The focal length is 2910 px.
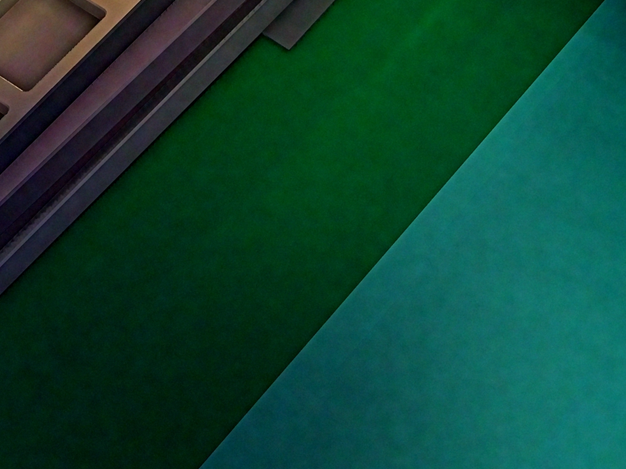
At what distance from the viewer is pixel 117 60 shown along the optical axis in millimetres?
1562

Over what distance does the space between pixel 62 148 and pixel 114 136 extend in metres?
0.061

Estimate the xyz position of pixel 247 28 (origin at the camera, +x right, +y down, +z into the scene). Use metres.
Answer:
(-0.037, -0.115, 1.633)

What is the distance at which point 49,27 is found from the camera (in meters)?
1.566

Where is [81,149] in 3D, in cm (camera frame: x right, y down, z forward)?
(-12.3, -4.5, 155.2)

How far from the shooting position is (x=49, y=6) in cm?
157.4

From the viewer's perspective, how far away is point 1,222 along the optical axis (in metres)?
1.530

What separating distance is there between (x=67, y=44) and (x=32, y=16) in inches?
1.14

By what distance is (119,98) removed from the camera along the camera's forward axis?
1.555 metres

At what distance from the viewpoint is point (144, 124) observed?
1.599 meters

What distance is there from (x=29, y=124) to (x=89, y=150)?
6.2cm

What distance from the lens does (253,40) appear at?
1.645 meters

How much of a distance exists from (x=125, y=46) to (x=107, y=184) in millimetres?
84

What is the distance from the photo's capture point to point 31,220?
61.77 inches
